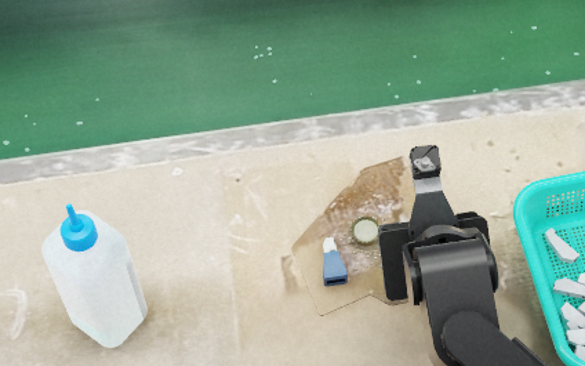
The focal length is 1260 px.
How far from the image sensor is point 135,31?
146.4cm

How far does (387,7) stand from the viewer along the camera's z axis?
147.0 centimetres

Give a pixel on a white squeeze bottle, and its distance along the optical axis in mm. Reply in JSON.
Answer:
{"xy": [94, 274], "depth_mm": 1123}

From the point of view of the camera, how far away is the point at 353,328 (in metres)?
1.246

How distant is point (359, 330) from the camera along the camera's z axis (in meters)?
1.244

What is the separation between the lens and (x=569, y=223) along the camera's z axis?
4.247 ft

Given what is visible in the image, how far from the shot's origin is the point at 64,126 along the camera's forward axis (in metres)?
1.399

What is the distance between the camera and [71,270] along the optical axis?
1.124 meters

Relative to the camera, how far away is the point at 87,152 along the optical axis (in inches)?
53.80
